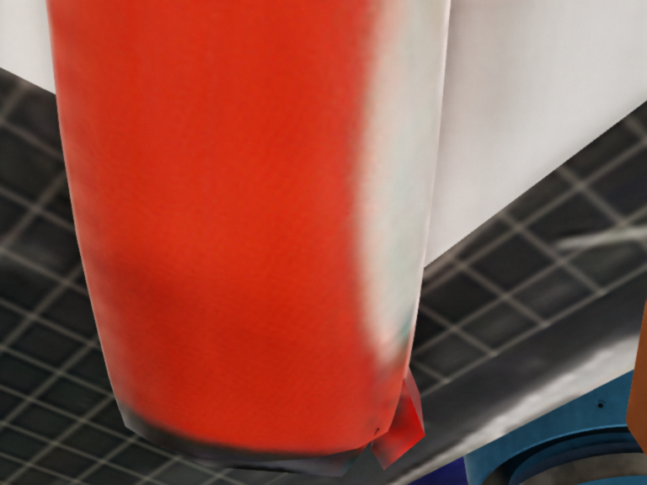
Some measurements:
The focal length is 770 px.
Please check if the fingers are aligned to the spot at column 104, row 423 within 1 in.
no

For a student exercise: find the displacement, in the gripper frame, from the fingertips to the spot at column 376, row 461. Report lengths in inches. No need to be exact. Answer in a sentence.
To land the fingertips on the spot at column 376, row 461, translate the gripper 0 in to the right, 2 in down and 2 in forward.

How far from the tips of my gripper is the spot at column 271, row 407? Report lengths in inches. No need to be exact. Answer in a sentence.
The spot at column 271, row 407 lies roughly 1 in from the fingertips.

